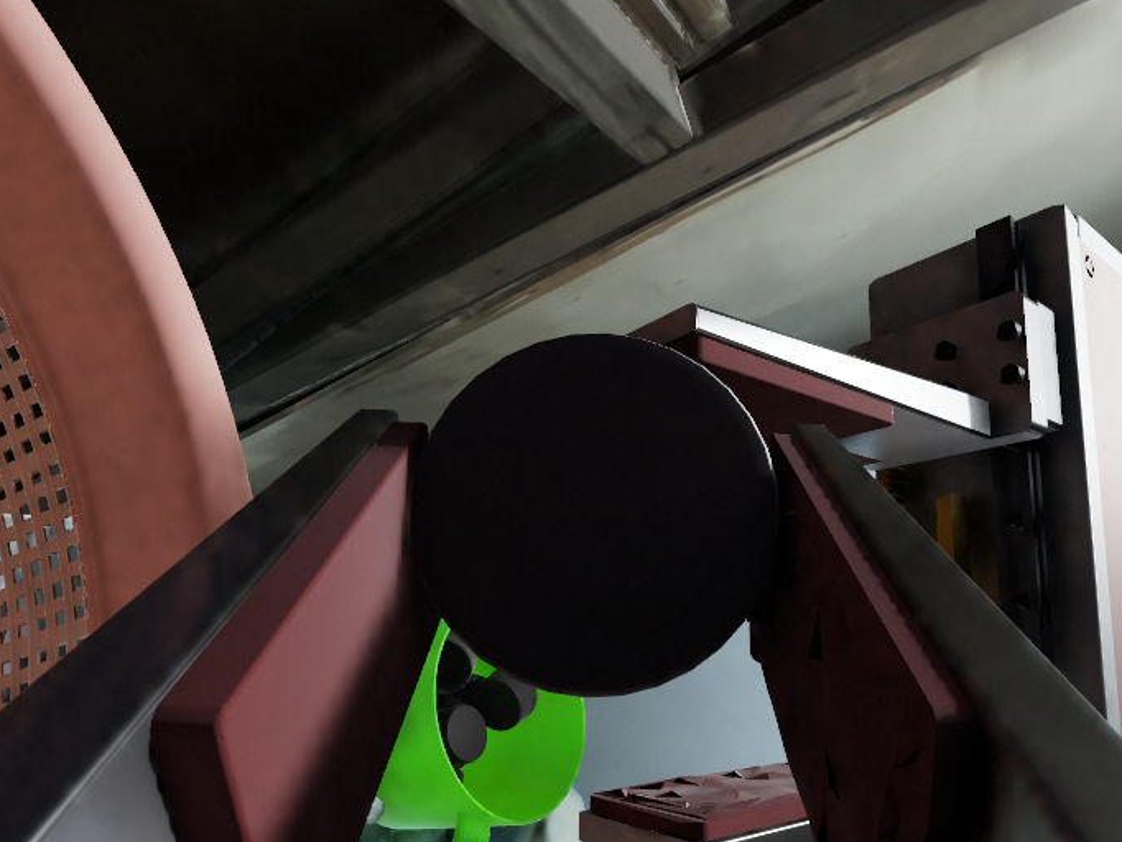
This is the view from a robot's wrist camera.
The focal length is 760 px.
Operator: 1 centimetre wide hole, the black cap at pixel [571, 505] pass or not
A) No
B) Yes
Robot: A
